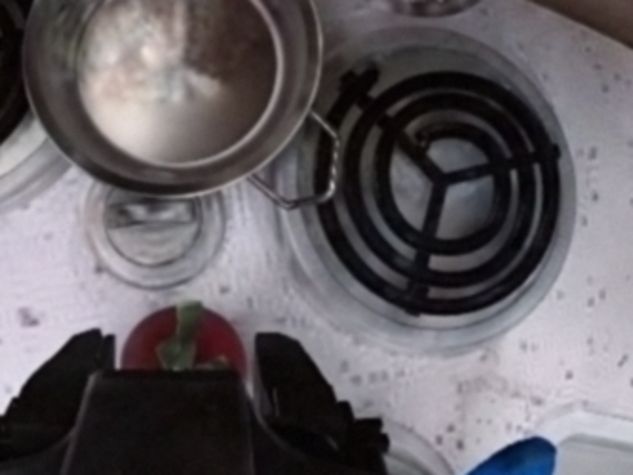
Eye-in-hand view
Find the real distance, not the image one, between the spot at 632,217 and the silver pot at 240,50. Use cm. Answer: Approx. 19.4 centimeters.
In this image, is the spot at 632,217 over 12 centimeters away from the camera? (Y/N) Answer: Y.
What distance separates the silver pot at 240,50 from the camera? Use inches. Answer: Approx. 8.4 inches.
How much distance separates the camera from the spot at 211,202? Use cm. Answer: Approx. 22.1 centimeters.
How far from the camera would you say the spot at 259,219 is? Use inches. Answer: Approx. 9.0 inches.
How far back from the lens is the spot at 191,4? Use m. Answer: Approx. 0.210 meters.
